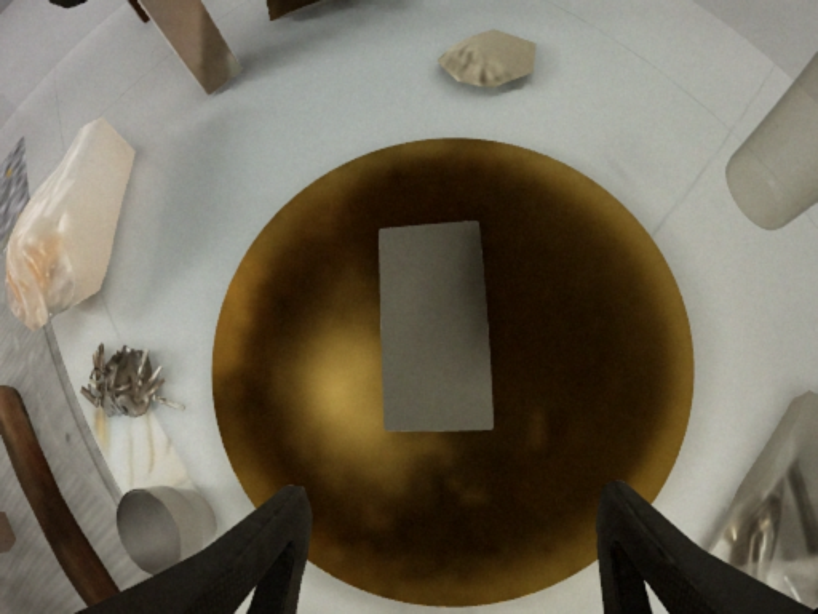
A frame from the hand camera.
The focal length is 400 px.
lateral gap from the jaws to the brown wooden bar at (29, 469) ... 382 mm left
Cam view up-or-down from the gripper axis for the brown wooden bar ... down
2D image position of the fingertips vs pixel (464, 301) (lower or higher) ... lower
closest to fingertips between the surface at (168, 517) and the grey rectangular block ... the grey rectangular block
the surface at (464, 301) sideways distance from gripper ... 6 mm right
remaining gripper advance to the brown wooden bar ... 53 mm
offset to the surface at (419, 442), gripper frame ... 14 mm left; 68 mm down; 95 mm forward
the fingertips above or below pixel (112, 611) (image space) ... above
